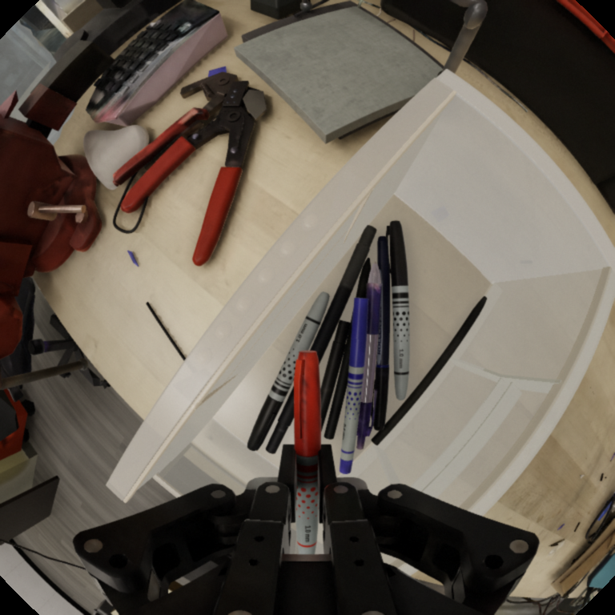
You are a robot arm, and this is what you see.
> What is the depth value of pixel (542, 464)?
About 20.2 centimeters.
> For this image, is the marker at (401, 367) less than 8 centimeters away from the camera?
No.
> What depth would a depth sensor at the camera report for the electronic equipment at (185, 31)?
About 17.7 centimeters.
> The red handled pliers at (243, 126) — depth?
About 20.2 centimeters.
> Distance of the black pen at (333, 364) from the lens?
About 19.8 centimeters.
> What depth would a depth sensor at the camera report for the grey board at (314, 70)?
About 17.5 centimeters.
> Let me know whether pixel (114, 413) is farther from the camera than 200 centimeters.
No.
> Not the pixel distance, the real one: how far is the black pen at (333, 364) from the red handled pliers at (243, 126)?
About 20.9 centimeters.
